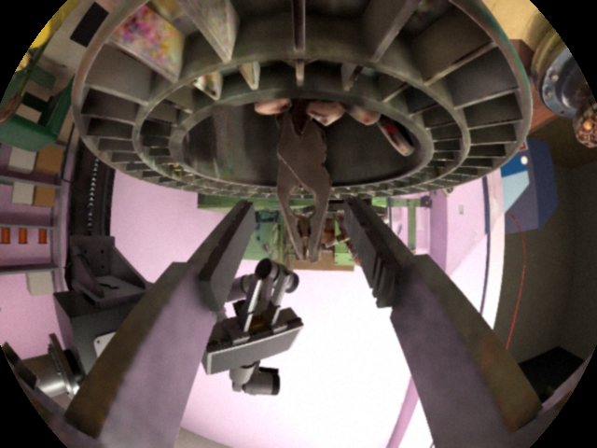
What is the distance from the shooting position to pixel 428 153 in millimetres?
62

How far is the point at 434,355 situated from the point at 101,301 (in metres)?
0.465

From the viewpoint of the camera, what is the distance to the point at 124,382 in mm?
17

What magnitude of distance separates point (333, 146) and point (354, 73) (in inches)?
3.95

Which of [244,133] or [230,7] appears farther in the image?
[244,133]

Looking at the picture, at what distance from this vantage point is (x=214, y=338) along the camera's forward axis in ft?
0.839

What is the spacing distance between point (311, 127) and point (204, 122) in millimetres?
55

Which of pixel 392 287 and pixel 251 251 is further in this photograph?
pixel 251 251

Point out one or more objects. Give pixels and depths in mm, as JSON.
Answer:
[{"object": "pink handled pliers", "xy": [296, 171], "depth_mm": 113}]

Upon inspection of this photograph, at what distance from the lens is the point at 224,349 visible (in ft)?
0.809

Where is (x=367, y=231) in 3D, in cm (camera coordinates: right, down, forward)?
(2.1, 0.2, 6.6)

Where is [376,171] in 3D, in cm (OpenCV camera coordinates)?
(4.1, -2.8, 10.9)

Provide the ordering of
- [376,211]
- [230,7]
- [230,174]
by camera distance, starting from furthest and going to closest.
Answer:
[376,211], [230,174], [230,7]

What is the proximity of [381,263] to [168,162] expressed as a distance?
8.5cm

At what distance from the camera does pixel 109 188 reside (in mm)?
469

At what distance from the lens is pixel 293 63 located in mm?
34

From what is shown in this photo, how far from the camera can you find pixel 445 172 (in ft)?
0.244

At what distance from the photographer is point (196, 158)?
88 millimetres
